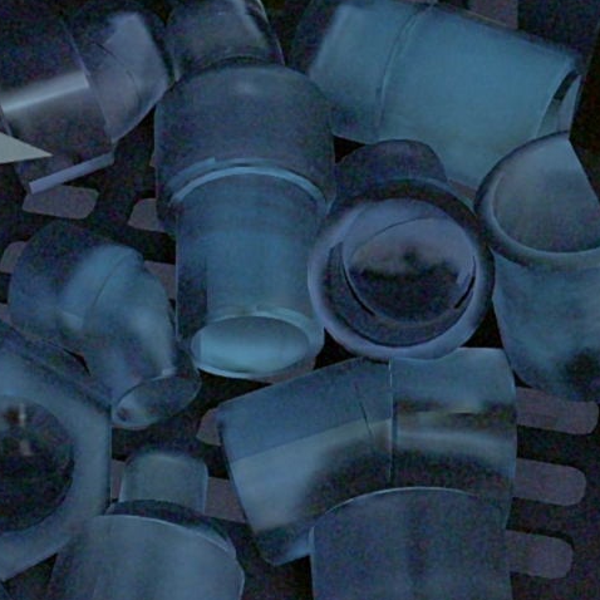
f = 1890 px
(1) Depth of the pipe fitting seen at (382, 211) from the viewer? Answer in a sentence.
Solution: The distance from the camera to the pipe fitting seen at (382, 211) comes out to 37.2 cm.
(2) Estimate the camera's range to pixel (402, 230). Answer in a sentence.
Solution: The estimated depth of pixel (402, 230) from the camera is 36.8 cm.
(3) does pixel (122, 214) sit further than 28 cm away from the lens
Write 1 for yes and 0 for no.
Solution: 1
(4) I'd like the distance from the camera to pixel (406, 278). Tell me briefly.
Solution: The z-distance from the camera to pixel (406, 278) is 36.8 cm.
(5) Depth reading at pixel (588, 186)? Tell me briefly.
Solution: Pixel (588, 186) sits 35.9 cm from the camera.
(6) how far is it pixel (402, 230) to the pipe fitting seen at (382, 211)
Answer in a sentence.
Solution: As the crow flies, pixel (402, 230) to the pipe fitting seen at (382, 211) is 0.6 cm.
